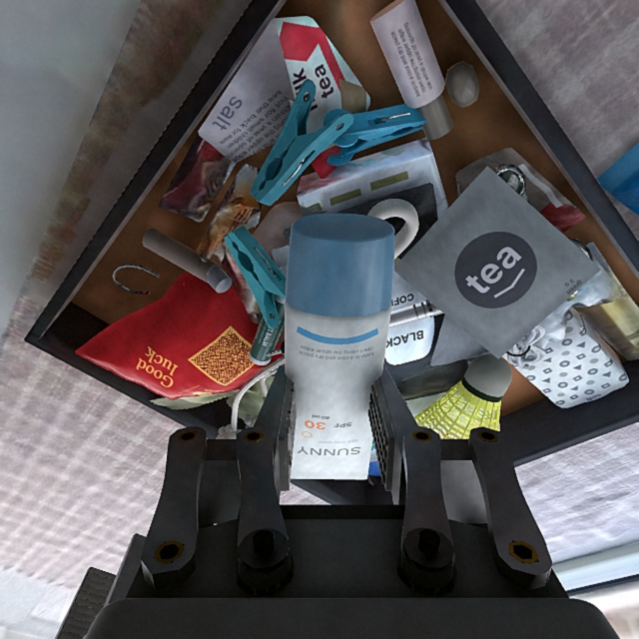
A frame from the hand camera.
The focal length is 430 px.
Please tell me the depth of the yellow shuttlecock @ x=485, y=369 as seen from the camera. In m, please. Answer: About 0.260 m
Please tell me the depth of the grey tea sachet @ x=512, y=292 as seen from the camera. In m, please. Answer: About 0.219 m
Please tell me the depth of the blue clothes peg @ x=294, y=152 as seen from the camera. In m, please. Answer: About 0.194 m
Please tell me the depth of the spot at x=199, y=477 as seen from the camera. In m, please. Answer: About 0.117 m
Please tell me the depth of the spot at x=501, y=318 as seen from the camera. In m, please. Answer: About 0.224 m
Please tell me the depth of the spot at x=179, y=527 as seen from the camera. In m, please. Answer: About 0.098 m
